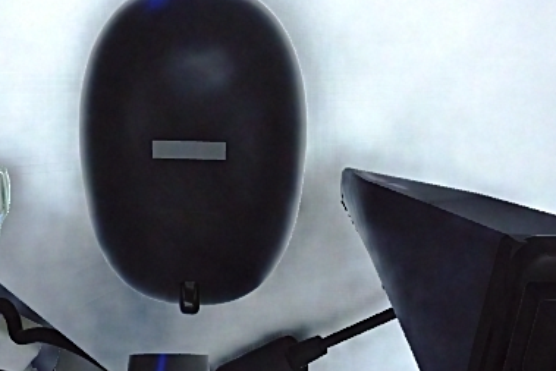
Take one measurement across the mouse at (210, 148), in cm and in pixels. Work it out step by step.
Physical size ≈ 5.8 cm
Edges: (79, 148), (306, 148)
Apparent size = 306 - 79 = 227 px
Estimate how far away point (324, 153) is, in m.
0.19
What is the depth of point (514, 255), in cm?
9.4
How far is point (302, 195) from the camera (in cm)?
20.0
